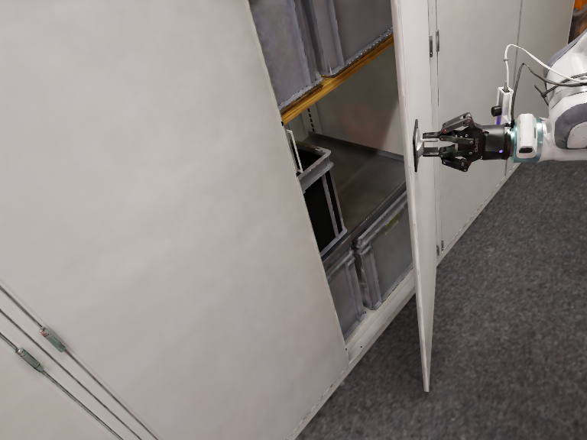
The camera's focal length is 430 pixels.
Measured from the camera, the cabinet door at [407, 63] is 0.78 meters away.
For point [559, 305] versus point [202, 409], closer to the camera is point [202, 409].
From where the picture was taken, point [477, 193] is about 2.02 meters away.
In this photo, of point [461, 375] and point [501, 163], the one closer to the camera is point [461, 375].
